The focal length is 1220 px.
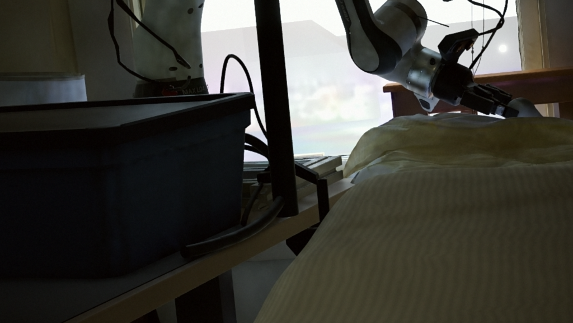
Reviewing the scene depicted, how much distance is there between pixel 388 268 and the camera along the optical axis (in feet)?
4.21

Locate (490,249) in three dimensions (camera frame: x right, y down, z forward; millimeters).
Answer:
(219, 94, 1314)

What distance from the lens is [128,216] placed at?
1395 mm

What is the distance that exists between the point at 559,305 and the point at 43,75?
1.67 m

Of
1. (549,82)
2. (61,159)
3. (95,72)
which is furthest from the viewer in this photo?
(95,72)

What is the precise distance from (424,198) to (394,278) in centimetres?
37.9

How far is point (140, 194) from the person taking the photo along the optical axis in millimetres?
1415

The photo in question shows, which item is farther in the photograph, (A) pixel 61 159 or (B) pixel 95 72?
(B) pixel 95 72

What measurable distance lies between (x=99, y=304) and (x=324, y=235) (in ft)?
1.06

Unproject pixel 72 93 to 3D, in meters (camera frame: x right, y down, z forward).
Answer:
(-0.415, -0.132, 2.372)

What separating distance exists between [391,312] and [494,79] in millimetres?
1440

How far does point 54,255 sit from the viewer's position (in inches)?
55.41

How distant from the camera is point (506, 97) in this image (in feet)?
7.65

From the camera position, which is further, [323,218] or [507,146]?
[507,146]

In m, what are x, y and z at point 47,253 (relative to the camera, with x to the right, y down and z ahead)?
(-0.276, 0.106, 1.411)

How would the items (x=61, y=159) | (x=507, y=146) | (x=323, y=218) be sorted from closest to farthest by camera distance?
(x=61, y=159) < (x=323, y=218) < (x=507, y=146)

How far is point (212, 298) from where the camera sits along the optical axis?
6.688 feet

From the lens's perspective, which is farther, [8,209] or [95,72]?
[95,72]

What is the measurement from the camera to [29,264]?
56.12 inches

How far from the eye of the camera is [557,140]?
6.417ft

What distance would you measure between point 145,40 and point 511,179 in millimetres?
637

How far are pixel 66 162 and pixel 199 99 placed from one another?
0.37 metres

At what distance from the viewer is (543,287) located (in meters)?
1.15
